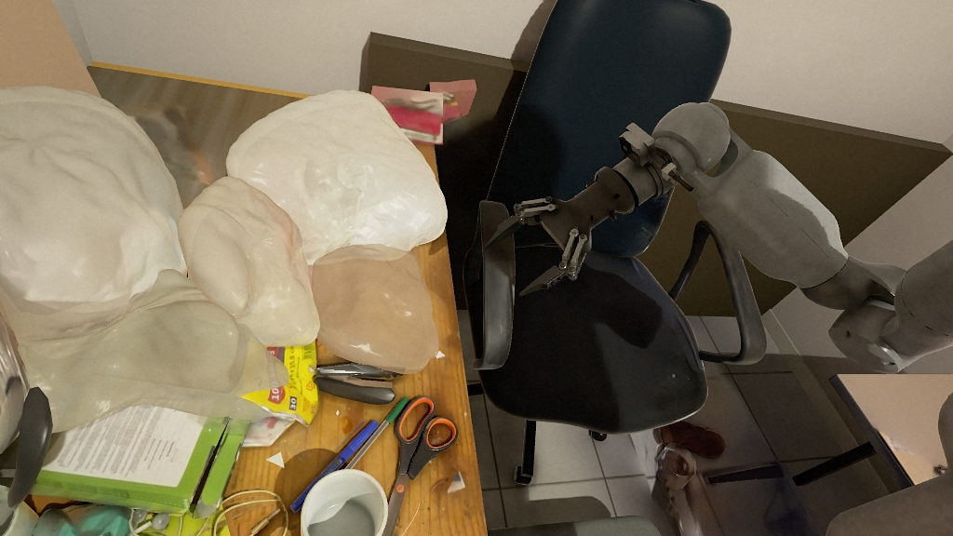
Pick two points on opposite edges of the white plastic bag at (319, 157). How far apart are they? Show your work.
Physical size ≈ 28.7 cm
Endpoints: (280, 108), (390, 246)
Size in the image = sqrt((390 - 280)^2 + (246 - 108)^2) = 176 px
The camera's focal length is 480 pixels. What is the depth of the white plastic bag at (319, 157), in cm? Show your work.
Depth = focal length * physical size / size in the image = 480 * 28.7 / 176 = 78.3 cm
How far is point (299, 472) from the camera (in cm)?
57.3
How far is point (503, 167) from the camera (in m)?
1.137
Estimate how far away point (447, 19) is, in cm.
104.9
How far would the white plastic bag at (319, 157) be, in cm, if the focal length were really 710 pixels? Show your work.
Depth = focal length * physical size / size in the image = 710 * 28.7 / 176 = 115.8 cm
